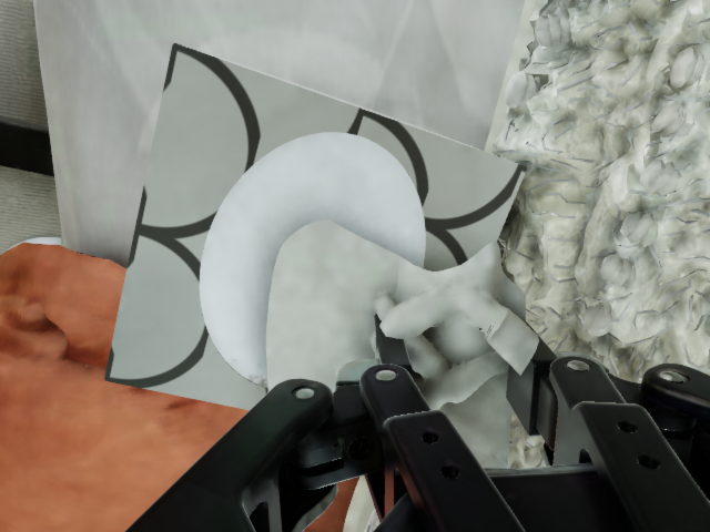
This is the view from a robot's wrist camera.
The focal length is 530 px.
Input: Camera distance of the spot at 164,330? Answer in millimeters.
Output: Estimated at 173 mm.
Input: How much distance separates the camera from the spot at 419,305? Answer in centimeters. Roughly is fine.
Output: About 14 cm.
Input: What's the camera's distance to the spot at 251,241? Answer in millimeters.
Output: Roughly 171 mm.
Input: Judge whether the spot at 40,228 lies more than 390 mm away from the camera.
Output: yes
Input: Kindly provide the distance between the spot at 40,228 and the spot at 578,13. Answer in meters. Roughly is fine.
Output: Just about 1.02 m.
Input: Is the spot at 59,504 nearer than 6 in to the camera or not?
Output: no
